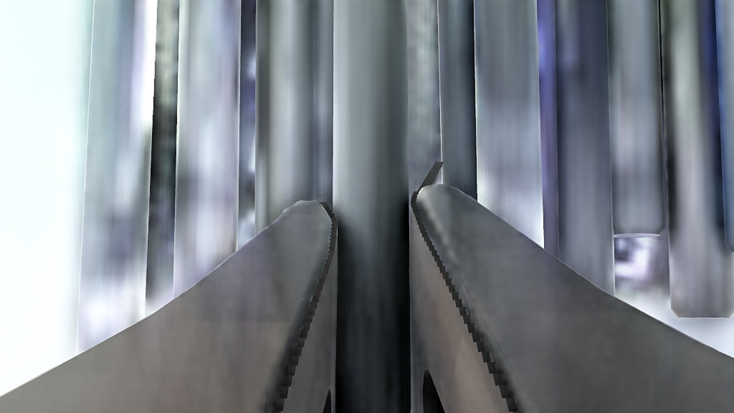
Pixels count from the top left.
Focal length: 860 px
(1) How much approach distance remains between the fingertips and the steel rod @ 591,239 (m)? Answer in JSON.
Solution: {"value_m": 0.011}
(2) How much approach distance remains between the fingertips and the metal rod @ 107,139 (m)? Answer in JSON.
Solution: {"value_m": 0.015}
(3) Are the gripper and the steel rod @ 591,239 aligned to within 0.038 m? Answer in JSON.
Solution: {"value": true}
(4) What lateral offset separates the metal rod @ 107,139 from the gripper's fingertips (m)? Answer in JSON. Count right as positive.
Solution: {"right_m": -0.028}
